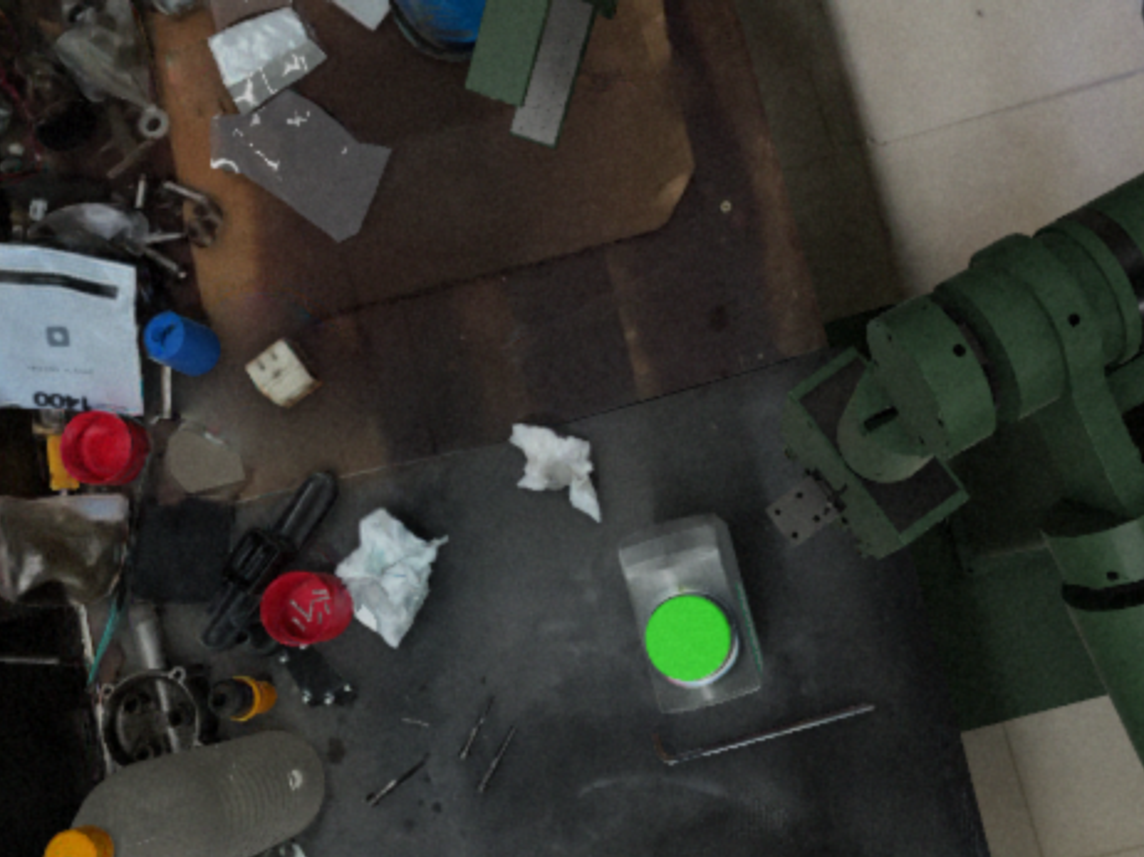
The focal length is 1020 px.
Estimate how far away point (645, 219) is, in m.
0.76
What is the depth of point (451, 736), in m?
0.73
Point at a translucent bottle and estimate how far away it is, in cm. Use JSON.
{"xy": [246, 798], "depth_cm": 62.6}
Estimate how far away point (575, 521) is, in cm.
74.1
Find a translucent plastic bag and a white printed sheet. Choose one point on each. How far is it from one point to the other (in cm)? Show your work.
Translucent plastic bag: at (283, 164), depth: about 76.7 cm
White printed sheet: at (80, 303), depth: about 72.3 cm
Difference in the image plane: about 16.8 cm
Depth difference = 76.7 - 72.3 = 4.4 cm
Distance = sqrt(difference in the image plane^2 + depth difference^2) = sqrt(16.8^2 + 4.4^2) = 17.4 cm
